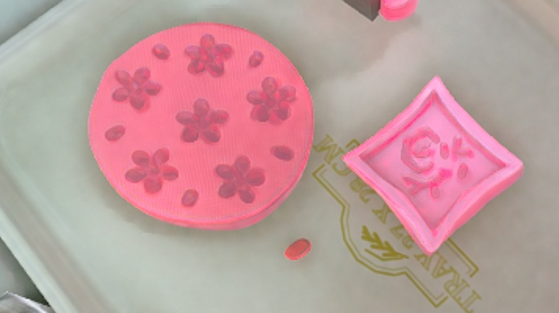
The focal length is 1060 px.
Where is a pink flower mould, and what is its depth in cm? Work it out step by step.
Location: (240, 141)
Edge pixels: (93, 97), (309, 151)
Size in pixels = √((309 − 93)² + (151 − 97)²) = 223 px
True size ≈ 10.6 cm
Distance from the camera = focal length × true size / size in pixels = 1060 × 10.6 / 223 = 50.4 cm
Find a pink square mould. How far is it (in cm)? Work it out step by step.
Location: (447, 172)
Edge pixels: (394, 119), (477, 212)
Size in pixels = √((477 − 394)² + (212 − 119)²) = 125 px
True size ≈ 5.7 cm
Distance from the camera = focal length × true size / size in pixels = 1060 × 5.7 / 125 = 48.3 cm
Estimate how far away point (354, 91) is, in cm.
51.8
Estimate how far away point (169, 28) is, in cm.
51.9
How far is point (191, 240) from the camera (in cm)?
49.1
